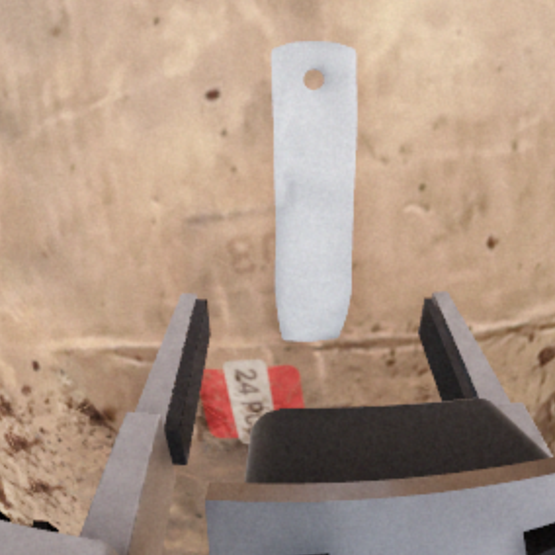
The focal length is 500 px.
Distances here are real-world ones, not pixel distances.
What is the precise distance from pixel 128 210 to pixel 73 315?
0.06m

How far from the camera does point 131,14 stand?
17.0 centimetres

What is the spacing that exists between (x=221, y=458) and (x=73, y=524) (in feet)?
0.38

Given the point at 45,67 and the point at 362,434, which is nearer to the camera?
the point at 362,434

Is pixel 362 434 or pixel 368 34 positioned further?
pixel 368 34

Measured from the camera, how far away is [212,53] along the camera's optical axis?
0.576ft

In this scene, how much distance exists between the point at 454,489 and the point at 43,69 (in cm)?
20.6

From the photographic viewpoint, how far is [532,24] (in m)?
0.17

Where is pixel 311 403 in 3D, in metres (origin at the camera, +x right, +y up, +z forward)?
(0.015, -0.058, 0.221)

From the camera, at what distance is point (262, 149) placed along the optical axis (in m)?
0.19

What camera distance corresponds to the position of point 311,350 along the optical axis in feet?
0.70

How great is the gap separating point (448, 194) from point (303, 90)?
0.07 meters

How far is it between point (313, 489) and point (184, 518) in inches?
10.40

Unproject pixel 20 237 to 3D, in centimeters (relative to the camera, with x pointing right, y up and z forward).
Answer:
(-11.6, 1.5, 20.3)

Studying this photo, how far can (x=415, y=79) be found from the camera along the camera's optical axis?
17.8 centimetres

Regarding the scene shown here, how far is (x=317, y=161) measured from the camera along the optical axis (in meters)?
0.19

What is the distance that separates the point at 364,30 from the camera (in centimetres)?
17.1

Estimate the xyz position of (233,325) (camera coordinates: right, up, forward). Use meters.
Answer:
(-0.019, -0.021, 0.213)

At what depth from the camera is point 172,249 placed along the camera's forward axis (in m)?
0.20

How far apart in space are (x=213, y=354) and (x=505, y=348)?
0.13m
